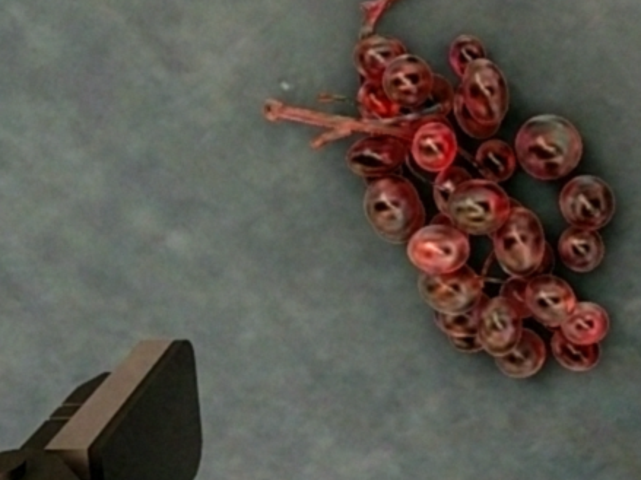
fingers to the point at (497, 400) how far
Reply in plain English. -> The gap from the gripper tips to the point at (497, 400) is around 20.7 cm.
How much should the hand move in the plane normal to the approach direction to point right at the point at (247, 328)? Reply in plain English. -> To center the point at (247, 328) on the tool axis, the gripper moves 8.2 cm to the left and 6.4 cm down.
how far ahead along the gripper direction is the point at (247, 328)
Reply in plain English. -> Counting only the direction the gripper points, the point at (247, 328) is ahead of the jaw tips by 18.6 cm.
